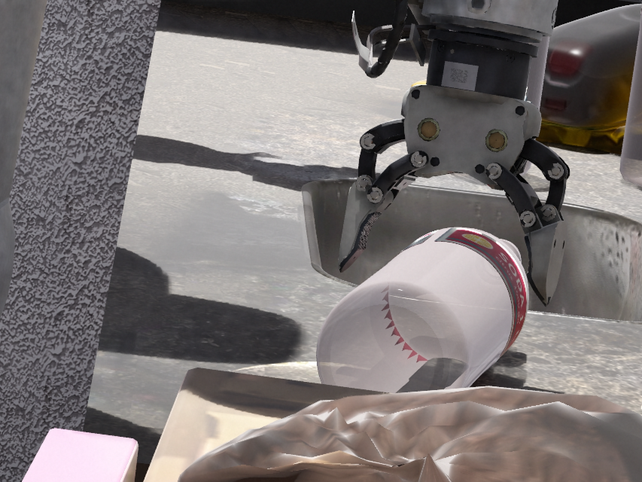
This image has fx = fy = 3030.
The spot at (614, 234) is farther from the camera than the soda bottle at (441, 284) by 72cm.
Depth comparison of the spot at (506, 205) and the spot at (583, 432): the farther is the spot at (506, 205).
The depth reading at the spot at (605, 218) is 234cm.
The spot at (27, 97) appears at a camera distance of 193cm.
